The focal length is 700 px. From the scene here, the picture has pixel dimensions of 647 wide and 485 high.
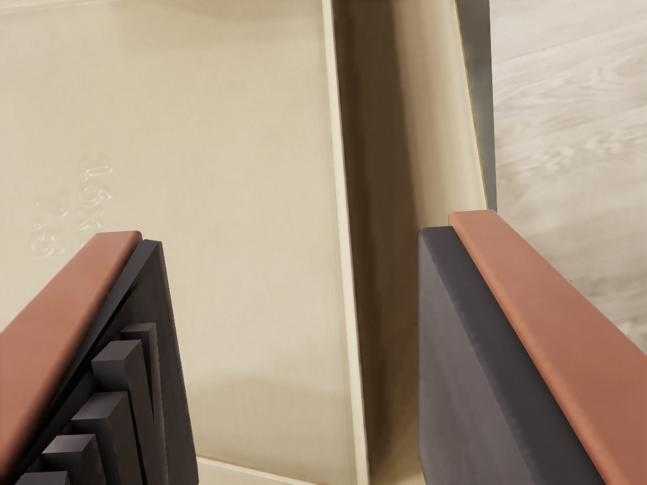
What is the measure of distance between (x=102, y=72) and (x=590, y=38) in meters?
1.103

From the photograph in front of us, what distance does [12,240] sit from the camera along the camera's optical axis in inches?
8.12

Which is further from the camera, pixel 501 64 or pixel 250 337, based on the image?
pixel 501 64

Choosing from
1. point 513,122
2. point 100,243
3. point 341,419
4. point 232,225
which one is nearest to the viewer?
point 100,243

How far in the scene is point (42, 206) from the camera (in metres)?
0.209

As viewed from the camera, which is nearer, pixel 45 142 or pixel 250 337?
pixel 250 337

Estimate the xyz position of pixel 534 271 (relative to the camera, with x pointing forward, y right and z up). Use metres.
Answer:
(0.051, 0.015, -0.002)

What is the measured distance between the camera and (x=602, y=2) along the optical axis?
118.2 cm

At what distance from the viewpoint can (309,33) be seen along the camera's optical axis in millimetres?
222

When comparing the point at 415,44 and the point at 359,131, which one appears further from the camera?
the point at 359,131

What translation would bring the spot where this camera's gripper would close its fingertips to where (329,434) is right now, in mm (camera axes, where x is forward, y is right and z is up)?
(111, 3, -38)

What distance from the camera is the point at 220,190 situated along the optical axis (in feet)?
0.675

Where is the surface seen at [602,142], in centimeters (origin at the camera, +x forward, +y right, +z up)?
(109.3, 43.4, 15.6)

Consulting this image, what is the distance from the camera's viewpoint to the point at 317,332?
18.9 centimetres

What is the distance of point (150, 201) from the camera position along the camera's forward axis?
207mm

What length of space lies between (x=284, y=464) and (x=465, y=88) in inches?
4.02

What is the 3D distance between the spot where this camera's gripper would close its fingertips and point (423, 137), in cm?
9.6

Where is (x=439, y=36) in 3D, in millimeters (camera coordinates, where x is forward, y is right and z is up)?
(150, 25, 44)

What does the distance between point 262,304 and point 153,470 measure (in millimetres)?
145

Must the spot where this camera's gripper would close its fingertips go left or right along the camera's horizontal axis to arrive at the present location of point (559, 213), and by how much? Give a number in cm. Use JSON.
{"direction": "right", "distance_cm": 35.8}

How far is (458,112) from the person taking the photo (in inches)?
5.52

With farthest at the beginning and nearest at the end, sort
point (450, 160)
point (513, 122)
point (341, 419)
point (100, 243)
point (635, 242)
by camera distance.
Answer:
point (513, 122) → point (635, 242) → point (341, 419) → point (450, 160) → point (100, 243)

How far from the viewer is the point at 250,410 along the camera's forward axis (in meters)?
0.183

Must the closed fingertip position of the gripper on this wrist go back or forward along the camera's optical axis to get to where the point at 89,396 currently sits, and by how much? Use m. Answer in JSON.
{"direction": "back", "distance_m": 0.026}

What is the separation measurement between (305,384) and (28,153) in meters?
0.112

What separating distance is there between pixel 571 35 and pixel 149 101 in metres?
1.096

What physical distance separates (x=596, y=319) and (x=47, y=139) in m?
0.205
